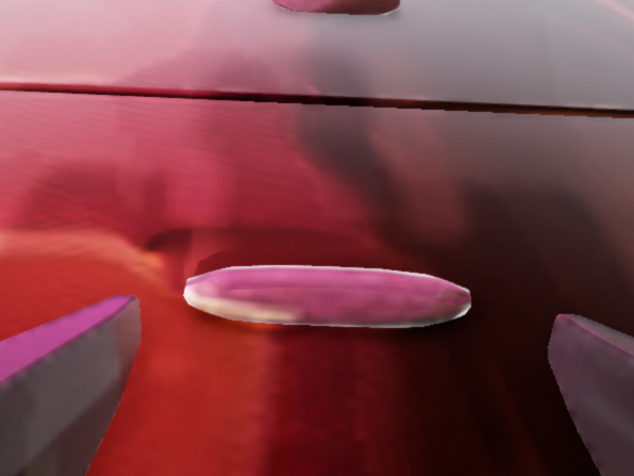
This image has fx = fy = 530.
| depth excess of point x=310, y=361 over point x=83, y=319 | 51 mm |
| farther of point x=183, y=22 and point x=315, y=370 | point x=183, y=22 |
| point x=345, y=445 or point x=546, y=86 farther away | point x=546, y=86 |
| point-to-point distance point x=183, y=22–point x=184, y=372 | 240 mm |
